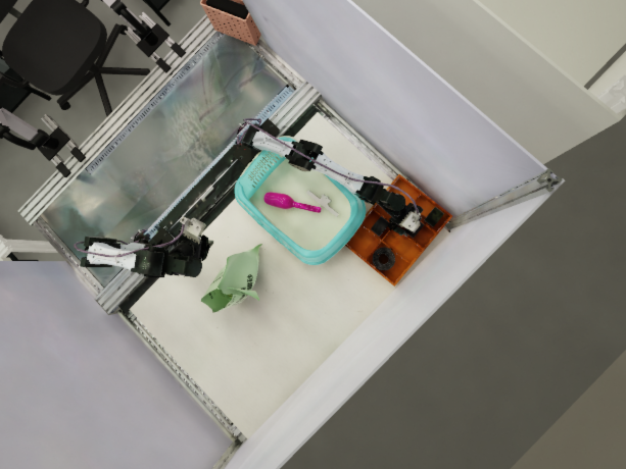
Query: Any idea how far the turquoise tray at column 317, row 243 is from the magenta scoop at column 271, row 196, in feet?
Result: 0.8 feet.
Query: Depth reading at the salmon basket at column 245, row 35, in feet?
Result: 5.7 feet.
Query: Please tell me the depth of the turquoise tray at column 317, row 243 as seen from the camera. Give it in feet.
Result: 5.6 feet.
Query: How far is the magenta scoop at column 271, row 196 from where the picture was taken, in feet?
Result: 5.6 feet.
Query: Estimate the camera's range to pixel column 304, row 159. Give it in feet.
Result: 4.8 feet.
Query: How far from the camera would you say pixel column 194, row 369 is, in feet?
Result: 5.8 feet.
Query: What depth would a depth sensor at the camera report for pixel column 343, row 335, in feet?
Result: 5.5 feet.
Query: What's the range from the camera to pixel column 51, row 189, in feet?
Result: 6.2 feet.
